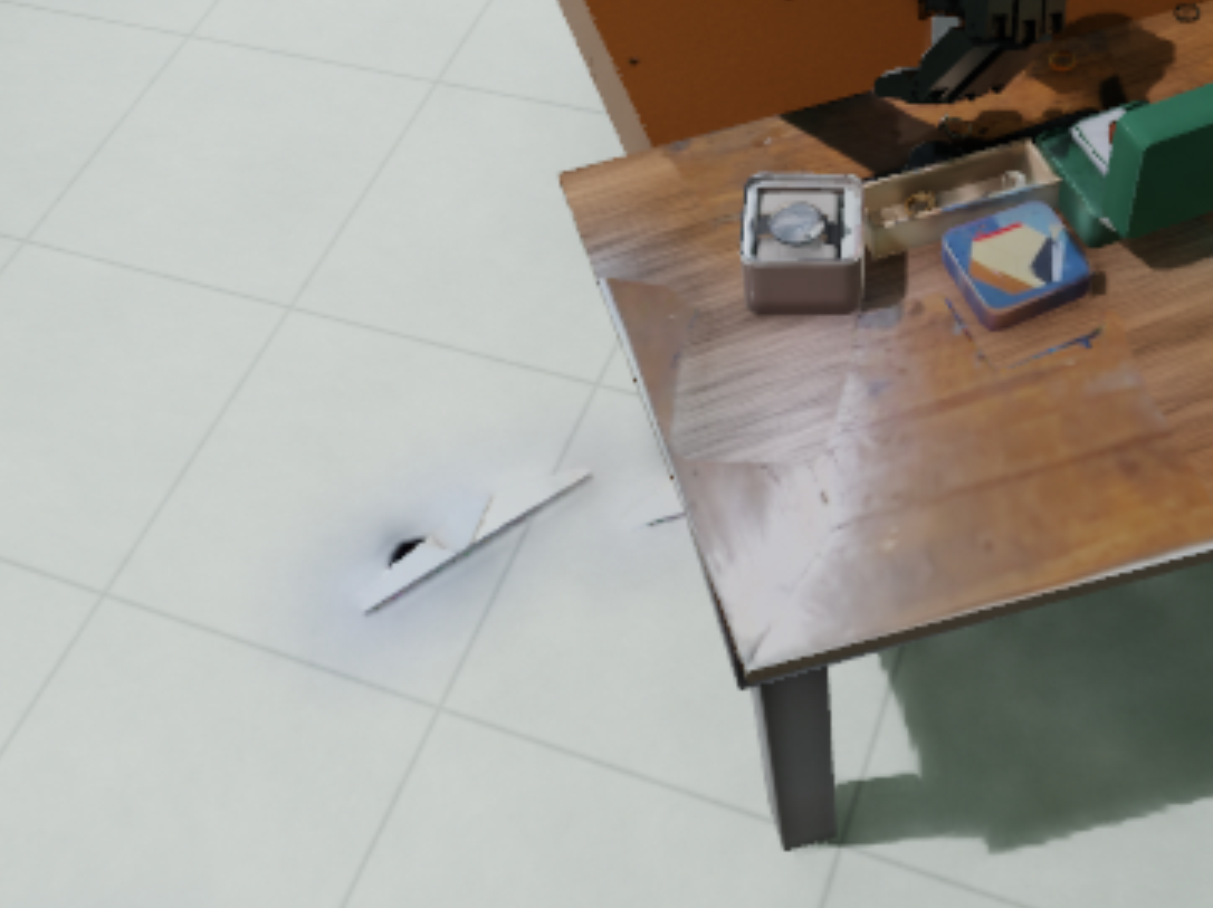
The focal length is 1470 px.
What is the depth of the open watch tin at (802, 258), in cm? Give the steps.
True span ≈ 10.8 cm
Opposite edges: (802, 174), (802, 314)
Span in pixels = 314 - 174 = 140 px
Depth = focal length · true span / span in pixels = 1470 · 10.8 / 140 = 113.4 cm
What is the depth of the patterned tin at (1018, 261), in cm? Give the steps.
True span ≈ 9.5 cm
Opposite edges: (958, 287), (1075, 238)
Span in pixels = √((1075 - 958)² + (287 - 238)²) = 127 px
Depth = focal length · true span / span in pixels = 1470 · 9.5 / 127 = 110.0 cm
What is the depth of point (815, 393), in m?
1.076
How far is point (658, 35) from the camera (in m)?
1.486
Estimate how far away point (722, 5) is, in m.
1.501
